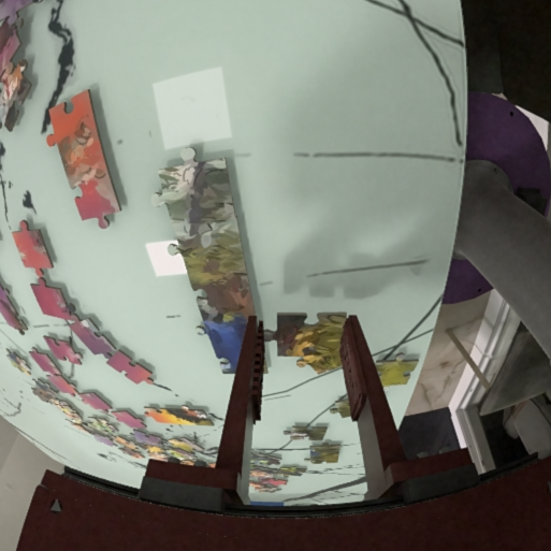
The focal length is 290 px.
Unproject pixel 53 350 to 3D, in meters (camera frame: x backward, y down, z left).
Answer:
(-0.203, 0.067, 0.199)

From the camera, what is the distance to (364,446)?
0.092m

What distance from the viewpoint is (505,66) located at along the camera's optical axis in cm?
24.3

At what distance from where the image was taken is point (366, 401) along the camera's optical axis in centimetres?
9.6

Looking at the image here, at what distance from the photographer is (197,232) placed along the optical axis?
0.438 ft

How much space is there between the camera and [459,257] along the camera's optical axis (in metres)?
0.624

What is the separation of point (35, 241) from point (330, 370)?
0.209 metres

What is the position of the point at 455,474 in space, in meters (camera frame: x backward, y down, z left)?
(-0.058, 0.056, -0.050)

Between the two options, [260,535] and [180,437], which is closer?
[260,535]

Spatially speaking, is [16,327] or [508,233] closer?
[16,327]

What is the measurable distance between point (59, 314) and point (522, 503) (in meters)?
0.265

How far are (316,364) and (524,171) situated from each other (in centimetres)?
71.3

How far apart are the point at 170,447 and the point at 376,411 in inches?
11.84

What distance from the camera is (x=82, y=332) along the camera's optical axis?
183mm

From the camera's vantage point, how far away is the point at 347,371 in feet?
0.395

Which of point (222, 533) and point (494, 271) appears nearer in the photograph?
point (222, 533)

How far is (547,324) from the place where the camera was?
265mm

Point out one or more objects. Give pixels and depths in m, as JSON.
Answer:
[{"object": "pink orange puzzle strip", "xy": [82, 146], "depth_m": 0.110}]
